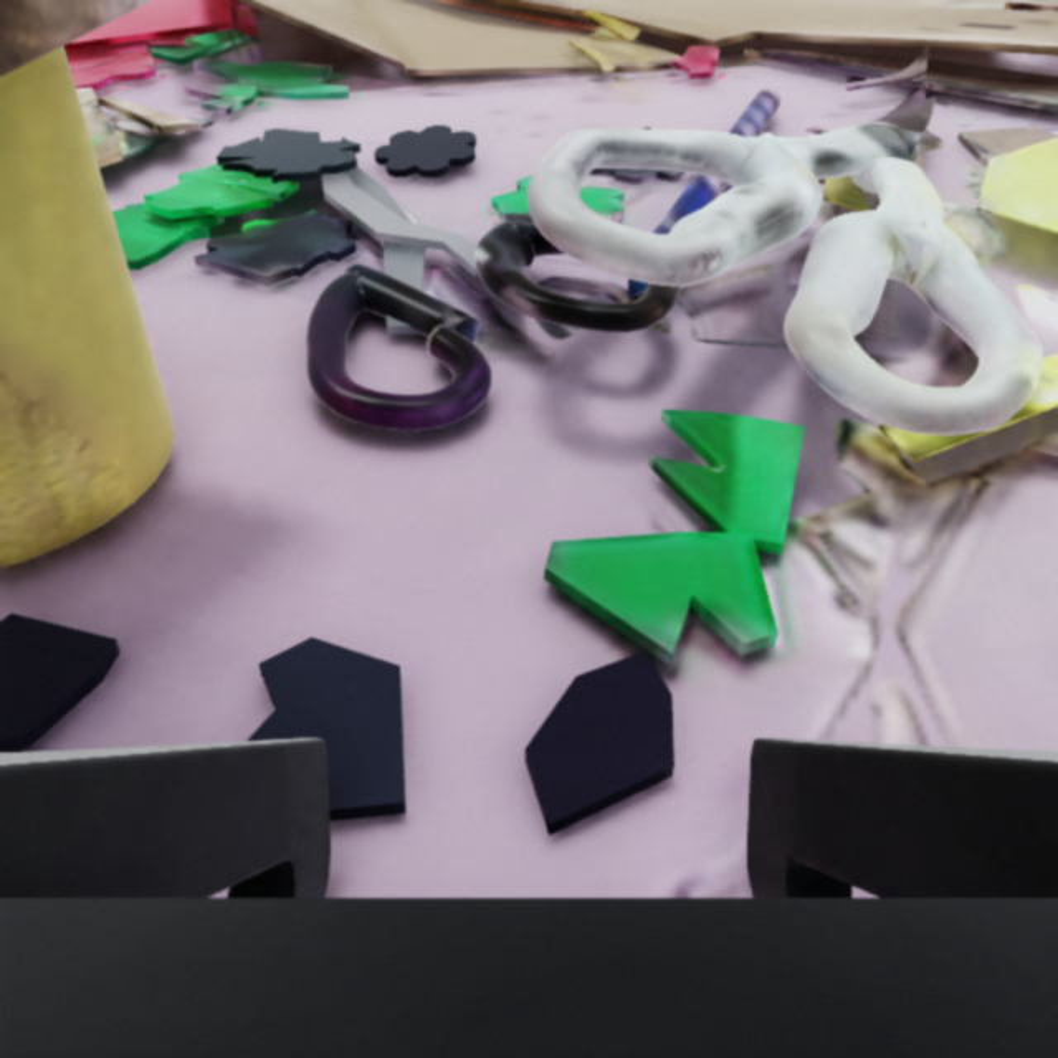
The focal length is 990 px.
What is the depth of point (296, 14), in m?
0.33
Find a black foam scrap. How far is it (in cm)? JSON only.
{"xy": [586, 769], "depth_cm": 11.1}
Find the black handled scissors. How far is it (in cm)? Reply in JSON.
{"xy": [376, 217], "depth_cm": 22.8}
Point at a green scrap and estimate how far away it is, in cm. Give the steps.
Location: (635, 602)
Endpoints: (580, 604), (766, 590)
Span in pixels = √((766 − 580)² + (604 − 590)²) = 187 px
Actual span ≈ 2.5 cm
Distance = focal length × actual span ÷ span in pixels = 990 × 2.5 ÷ 187 = 13.2 cm
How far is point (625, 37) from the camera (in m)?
0.36
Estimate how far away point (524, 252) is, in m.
0.21
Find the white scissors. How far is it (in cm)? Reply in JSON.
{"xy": [835, 276], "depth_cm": 16.2}
